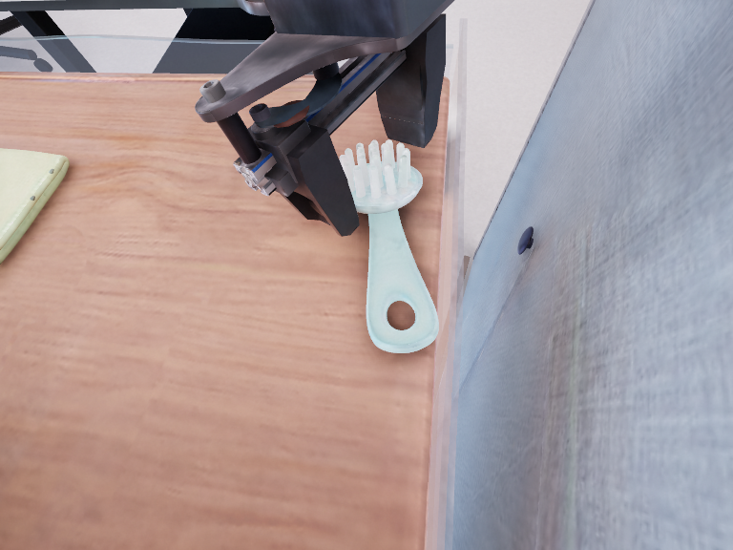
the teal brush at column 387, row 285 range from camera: 13.8 cm.
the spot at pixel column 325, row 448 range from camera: 11.7 cm.
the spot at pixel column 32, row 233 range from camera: 17.1 cm.
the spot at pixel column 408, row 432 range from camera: 11.7 cm.
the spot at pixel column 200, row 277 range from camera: 15.1 cm.
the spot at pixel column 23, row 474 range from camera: 12.2 cm.
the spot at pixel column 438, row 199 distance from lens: 16.0 cm.
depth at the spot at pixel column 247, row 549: 10.6 cm.
